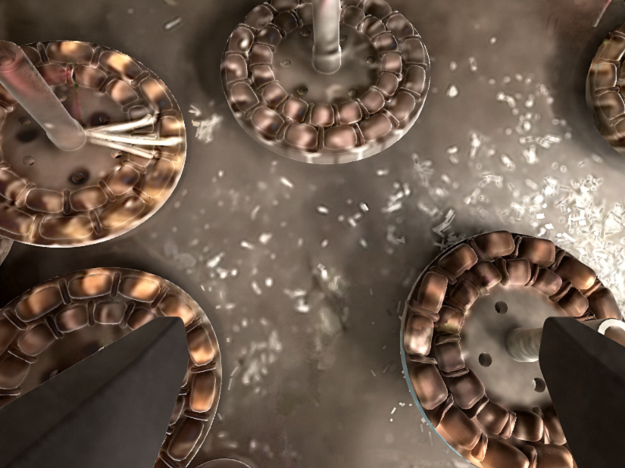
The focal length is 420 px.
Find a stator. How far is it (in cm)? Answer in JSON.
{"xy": [35, 84], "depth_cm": 19.8}
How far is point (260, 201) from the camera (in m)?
0.30
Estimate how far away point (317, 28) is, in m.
0.24
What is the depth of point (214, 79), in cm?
31.9
